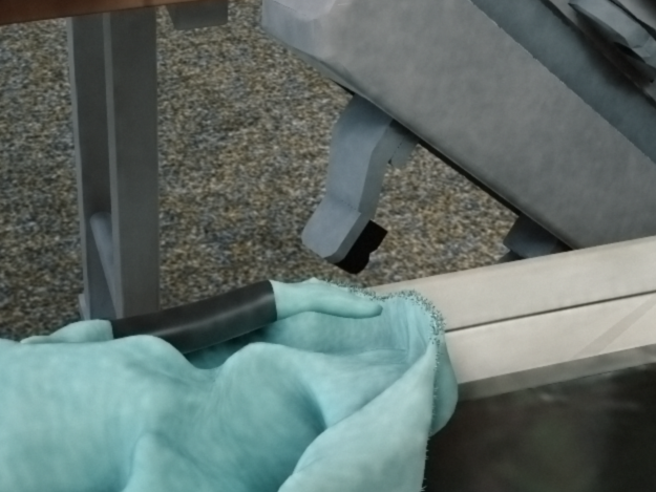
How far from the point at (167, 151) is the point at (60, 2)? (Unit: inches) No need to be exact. ~28 inches
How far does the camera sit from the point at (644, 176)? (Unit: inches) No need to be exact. ~19 inches
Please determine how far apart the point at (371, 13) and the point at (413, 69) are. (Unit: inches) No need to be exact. ~1 inch
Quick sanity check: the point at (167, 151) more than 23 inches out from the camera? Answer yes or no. yes
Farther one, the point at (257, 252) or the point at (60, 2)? the point at (257, 252)
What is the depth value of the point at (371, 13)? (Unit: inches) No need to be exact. ~15 inches
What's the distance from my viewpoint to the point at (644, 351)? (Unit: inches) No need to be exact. ~16 inches
